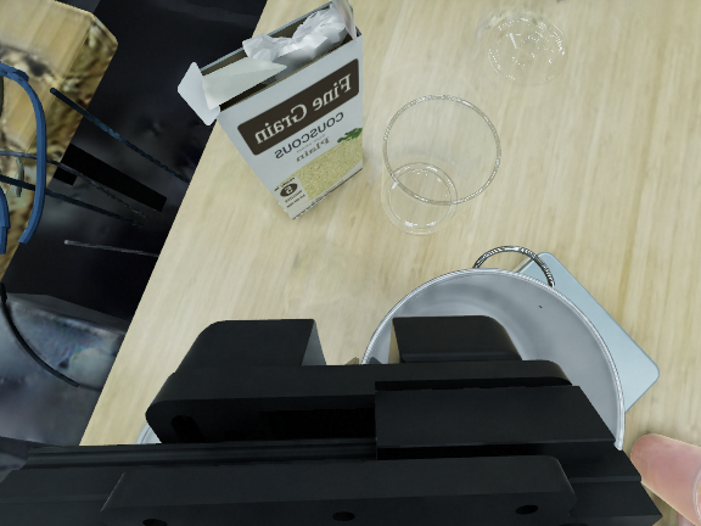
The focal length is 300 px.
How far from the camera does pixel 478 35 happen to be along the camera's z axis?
342 mm

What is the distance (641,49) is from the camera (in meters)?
0.327

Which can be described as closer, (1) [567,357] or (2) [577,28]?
(1) [567,357]

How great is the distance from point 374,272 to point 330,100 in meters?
0.162

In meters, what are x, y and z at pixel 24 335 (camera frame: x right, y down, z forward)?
(-0.924, 0.209, 0.960)

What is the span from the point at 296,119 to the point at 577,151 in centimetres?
30.7

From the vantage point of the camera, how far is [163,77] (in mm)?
1283

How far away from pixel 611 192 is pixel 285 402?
0.401 m

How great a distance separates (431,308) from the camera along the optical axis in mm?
189

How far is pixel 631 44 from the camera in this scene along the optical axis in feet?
1.079

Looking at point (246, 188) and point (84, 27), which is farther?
point (84, 27)

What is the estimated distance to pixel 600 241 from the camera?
295 mm

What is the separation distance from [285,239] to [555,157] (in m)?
0.303

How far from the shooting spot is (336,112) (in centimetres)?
21.3

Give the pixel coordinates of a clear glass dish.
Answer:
(511, 46)

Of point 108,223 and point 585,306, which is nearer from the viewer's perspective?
point 585,306

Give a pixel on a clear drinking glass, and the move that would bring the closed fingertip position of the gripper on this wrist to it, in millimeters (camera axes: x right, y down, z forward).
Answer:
[437, 133], offset (72, -170, 105)

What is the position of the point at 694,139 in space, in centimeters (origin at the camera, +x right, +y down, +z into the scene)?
(38.3, -13.7, 30.6)

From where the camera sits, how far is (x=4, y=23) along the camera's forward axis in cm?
46.4
